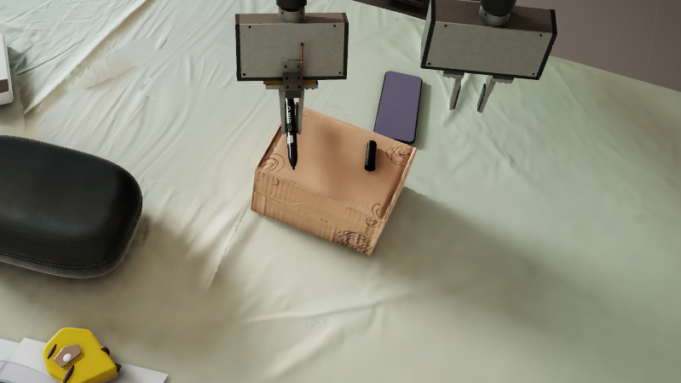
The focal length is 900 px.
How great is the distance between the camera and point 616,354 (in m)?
1.298

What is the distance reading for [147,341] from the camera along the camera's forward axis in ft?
4.092

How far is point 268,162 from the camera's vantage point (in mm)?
1305

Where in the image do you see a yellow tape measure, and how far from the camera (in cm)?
[66,358], 118.8 cm

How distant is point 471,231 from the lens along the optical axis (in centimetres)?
139.8

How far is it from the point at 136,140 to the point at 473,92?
1.896 ft

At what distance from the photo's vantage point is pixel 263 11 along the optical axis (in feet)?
5.359

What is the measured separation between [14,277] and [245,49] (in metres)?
0.470

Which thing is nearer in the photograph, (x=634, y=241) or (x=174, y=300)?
(x=174, y=300)

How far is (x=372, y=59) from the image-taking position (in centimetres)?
158.8

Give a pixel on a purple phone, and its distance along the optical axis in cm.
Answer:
[396, 105], 152.0 cm

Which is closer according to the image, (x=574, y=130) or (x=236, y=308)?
(x=236, y=308)

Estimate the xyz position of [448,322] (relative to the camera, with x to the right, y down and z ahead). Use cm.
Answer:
(15.7, 19.0, 130.5)

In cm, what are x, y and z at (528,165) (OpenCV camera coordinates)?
(30.9, -4.3, 148.1)

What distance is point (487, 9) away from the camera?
1.067m

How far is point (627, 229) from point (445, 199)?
0.290m

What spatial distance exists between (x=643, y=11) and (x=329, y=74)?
186.9cm

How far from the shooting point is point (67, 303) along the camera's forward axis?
1.270m

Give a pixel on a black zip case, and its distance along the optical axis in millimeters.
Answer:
[66, 214], 1234 millimeters

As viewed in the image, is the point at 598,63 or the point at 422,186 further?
the point at 598,63
